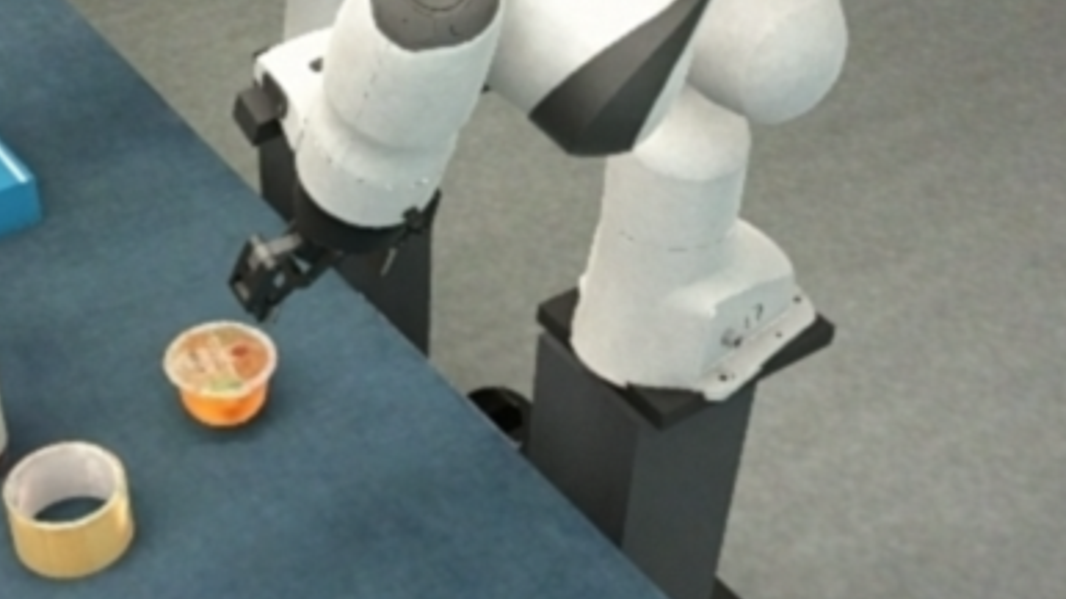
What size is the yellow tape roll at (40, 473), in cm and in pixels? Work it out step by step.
Physical span ≈ 10.4 cm
Opposite edges: (56, 444), (82, 576)
Span in the image = √((82 - 56)² + (576 - 444)²) = 135 px
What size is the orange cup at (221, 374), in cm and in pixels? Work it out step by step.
Physical span ≈ 8.3 cm
Opposite edges: (165, 374), (269, 374)
Span in the image = 269 - 165 = 104 px
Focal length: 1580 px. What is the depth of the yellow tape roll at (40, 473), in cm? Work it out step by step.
Distance from the camera = focal length · physical span / span in the image = 1580 · 10.4 / 135 = 121.7 cm
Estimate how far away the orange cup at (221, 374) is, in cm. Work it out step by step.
Distance from the camera = focal length · physical span / span in the image = 1580 · 8.3 / 104 = 126.1 cm
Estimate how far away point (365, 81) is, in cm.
83.2
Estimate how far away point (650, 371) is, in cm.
132.7
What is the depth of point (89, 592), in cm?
116.9
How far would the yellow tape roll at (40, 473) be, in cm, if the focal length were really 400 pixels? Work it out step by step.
Distance from the camera = focal length · physical span / span in the image = 400 · 10.4 / 135 = 30.8 cm
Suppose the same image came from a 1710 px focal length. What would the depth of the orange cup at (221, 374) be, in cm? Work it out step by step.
Distance from the camera = focal length · physical span / span in the image = 1710 · 8.3 / 104 = 136.5 cm
